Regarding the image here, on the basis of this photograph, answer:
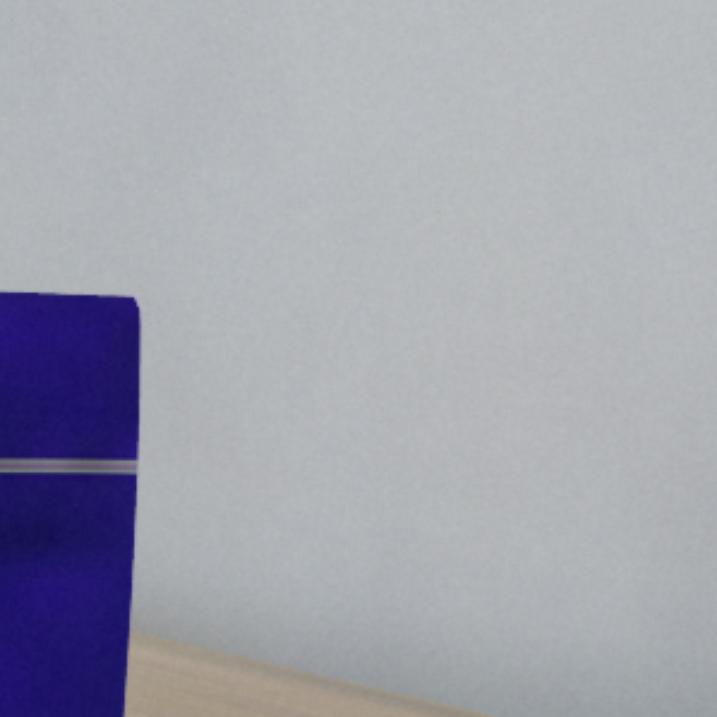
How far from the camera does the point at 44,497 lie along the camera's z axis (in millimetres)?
348

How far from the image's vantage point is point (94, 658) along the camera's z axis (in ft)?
1.12

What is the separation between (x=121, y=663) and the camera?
1.123ft

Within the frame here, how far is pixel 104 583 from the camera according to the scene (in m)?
0.35

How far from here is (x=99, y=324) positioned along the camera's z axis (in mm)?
354

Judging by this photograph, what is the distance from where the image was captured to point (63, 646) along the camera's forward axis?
342mm

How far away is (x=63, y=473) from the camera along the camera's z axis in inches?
13.77

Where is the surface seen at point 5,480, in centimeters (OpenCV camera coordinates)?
(-8.5, 3.0, 34.8)

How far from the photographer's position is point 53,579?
345 millimetres

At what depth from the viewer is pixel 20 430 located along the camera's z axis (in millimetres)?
349

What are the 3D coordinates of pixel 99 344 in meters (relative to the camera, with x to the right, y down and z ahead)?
(-0.064, -0.004, 0.354)

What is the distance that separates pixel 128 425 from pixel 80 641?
5.3cm

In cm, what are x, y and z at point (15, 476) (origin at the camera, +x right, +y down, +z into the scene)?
(-8.3, 2.8, 34.8)
